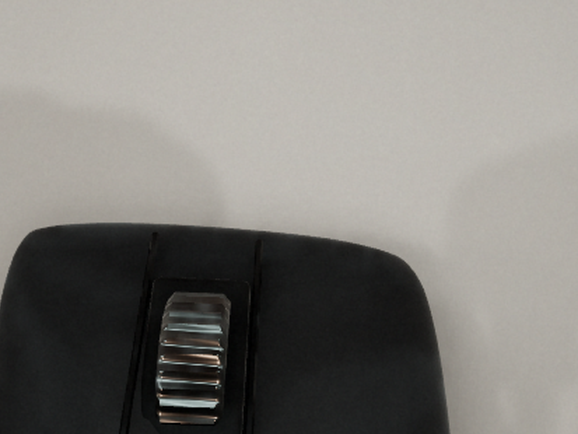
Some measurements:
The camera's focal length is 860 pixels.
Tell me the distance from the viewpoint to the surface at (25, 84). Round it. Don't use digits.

Fifteen centimetres

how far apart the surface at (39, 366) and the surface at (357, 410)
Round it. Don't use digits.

Four centimetres

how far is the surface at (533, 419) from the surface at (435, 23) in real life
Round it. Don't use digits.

Seven centimetres

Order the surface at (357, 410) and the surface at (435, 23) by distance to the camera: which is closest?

The surface at (357, 410)

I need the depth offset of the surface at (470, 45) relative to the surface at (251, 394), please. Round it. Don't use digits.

Six centimetres

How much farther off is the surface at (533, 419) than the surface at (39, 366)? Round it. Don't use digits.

Four centimetres

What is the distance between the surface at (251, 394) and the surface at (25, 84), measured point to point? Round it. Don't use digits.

Eight centimetres

